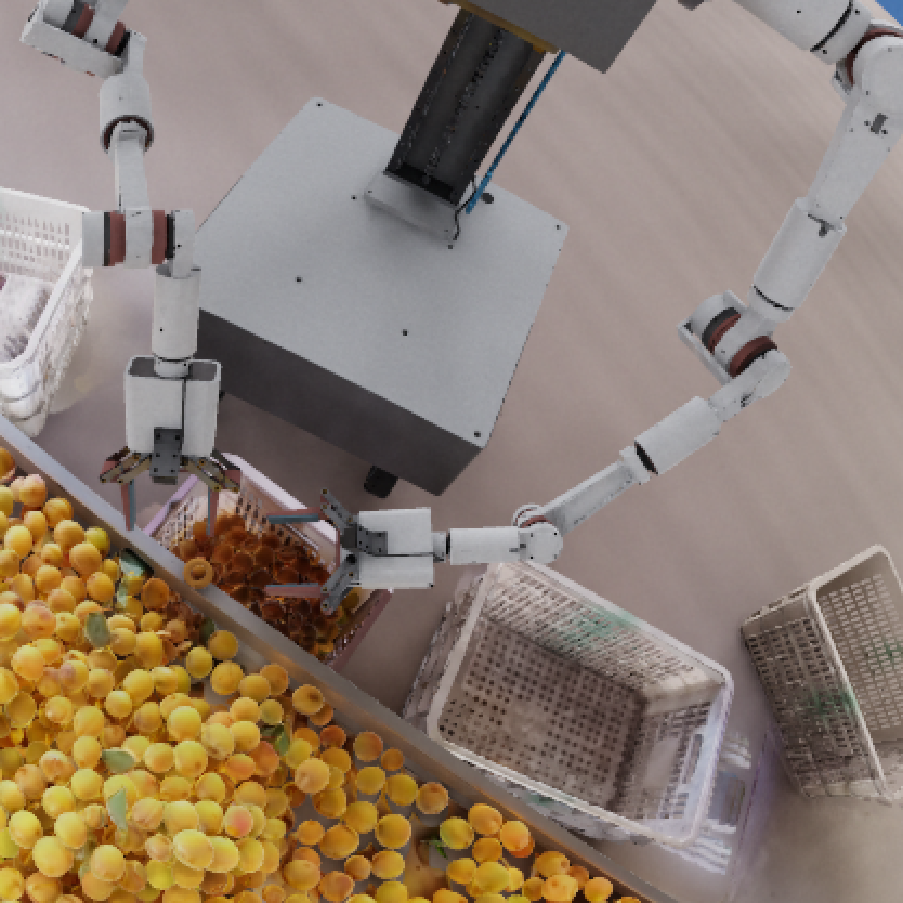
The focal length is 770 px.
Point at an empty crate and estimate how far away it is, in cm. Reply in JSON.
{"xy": [600, 813], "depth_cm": 115.3}
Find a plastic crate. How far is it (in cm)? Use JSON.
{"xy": [804, 665], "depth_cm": 155.9}
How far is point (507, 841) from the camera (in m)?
0.895
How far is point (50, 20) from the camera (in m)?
0.580
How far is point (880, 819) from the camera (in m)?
1.720
